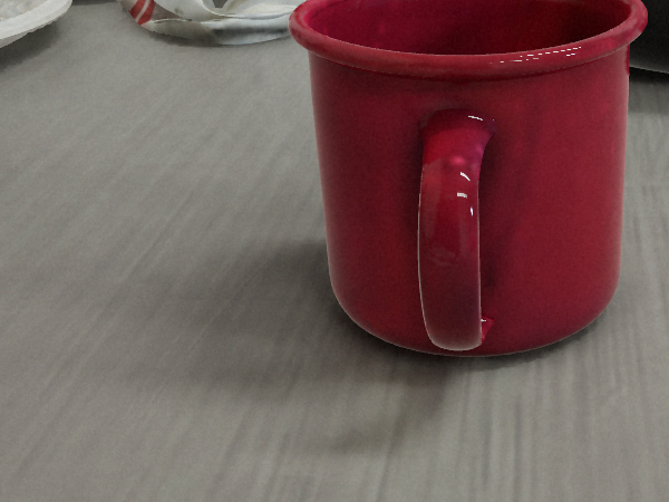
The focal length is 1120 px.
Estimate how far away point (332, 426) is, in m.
0.260
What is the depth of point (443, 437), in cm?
25.4
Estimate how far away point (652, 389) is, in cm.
26.9
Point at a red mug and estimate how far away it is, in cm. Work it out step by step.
Location: (486, 155)
Opposite edges: (317, 162), (625, 162)
Size in the image = 625 - 317 = 308 px
Actual size ≈ 7.7 cm
Distance from the camera = focal length · actual size / size in the image = 1120 · 7.7 / 308 = 28.0 cm
